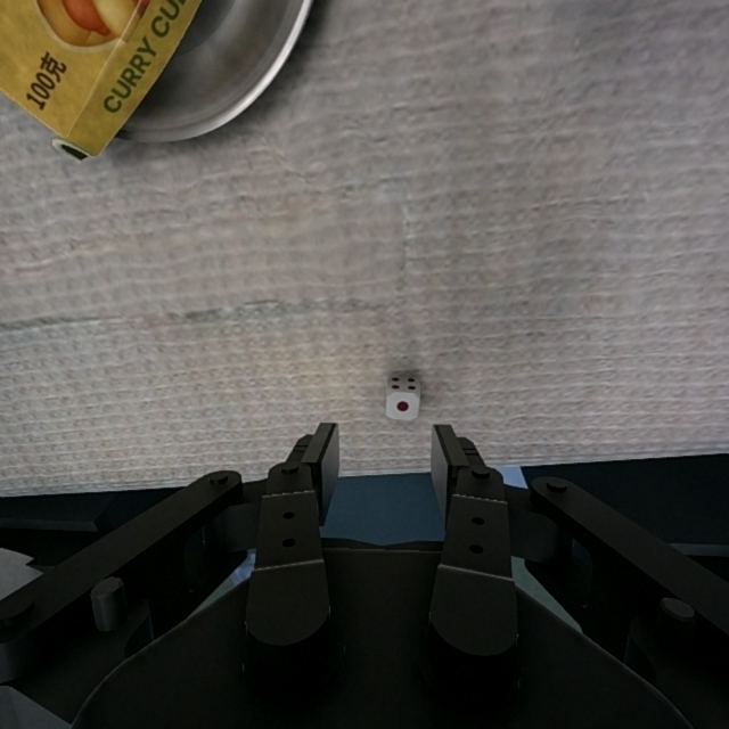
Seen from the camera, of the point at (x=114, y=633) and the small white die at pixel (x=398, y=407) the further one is the small white die at pixel (x=398, y=407).
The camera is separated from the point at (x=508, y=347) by 18.8 cm.
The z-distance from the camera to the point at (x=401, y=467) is 22.8 cm.
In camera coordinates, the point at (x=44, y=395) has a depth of 22.6 cm.
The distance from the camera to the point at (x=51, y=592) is 7.1 cm.
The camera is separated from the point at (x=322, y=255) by 17.6 cm.
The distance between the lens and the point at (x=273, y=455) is 23.2 cm.
